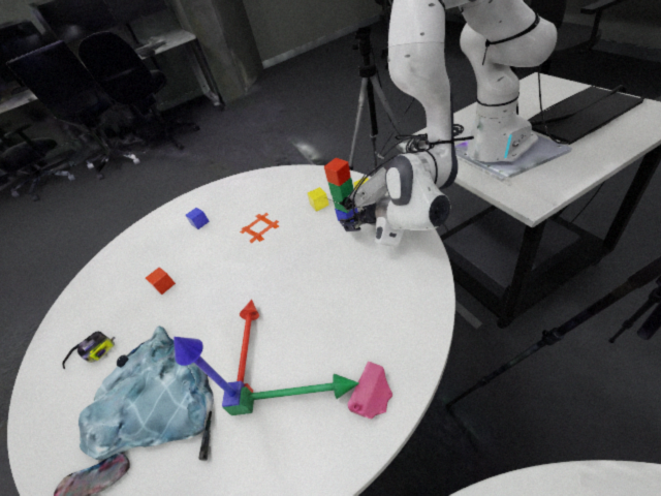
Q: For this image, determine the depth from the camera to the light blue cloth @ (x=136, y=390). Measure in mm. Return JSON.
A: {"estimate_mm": 786}
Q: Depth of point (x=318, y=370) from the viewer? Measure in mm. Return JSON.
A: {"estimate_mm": 768}
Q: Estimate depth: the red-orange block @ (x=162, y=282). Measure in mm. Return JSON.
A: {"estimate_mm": 1014}
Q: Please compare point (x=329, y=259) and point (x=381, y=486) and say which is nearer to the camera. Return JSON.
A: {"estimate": "point (x=329, y=259)"}
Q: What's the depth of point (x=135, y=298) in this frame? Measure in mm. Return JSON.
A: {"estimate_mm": 1042}
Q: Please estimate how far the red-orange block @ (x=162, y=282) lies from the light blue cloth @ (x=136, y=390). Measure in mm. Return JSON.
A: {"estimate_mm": 319}
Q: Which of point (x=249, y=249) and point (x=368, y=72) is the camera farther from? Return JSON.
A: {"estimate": "point (x=368, y=72)"}
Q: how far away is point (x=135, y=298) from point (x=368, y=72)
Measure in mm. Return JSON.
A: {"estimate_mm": 1208}
